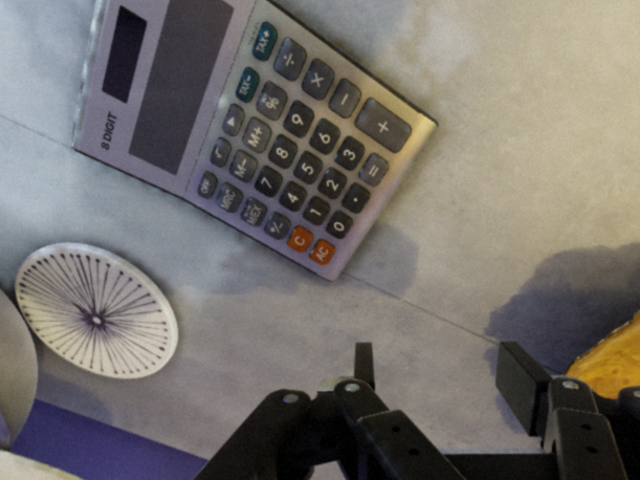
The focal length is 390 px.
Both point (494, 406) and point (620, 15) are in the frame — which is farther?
point (494, 406)

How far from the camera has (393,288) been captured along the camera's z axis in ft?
0.761

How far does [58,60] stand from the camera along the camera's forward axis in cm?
22.7

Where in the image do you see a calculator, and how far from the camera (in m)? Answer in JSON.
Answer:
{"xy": [313, 153], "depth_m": 0.202}

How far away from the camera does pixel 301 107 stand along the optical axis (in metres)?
0.193

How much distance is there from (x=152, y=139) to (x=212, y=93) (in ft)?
0.122

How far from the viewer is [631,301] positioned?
0.203 meters

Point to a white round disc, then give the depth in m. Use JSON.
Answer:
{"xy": [111, 313], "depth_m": 0.271}

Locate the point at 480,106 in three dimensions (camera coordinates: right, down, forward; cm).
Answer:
(7.9, -5.9, 19.0)

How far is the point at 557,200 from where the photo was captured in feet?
0.640

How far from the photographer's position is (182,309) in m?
0.269

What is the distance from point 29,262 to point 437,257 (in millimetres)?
249

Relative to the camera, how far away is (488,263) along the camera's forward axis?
21.4 centimetres

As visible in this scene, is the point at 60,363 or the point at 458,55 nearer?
the point at 458,55

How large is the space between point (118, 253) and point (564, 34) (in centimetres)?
26.3

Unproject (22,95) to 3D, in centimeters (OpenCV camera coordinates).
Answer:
(-14.5, -6.6, 23.8)

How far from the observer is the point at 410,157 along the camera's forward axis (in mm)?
195

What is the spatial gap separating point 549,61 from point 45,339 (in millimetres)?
346

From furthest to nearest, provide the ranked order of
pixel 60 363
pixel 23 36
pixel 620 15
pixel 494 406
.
pixel 60 363 > pixel 494 406 > pixel 23 36 > pixel 620 15
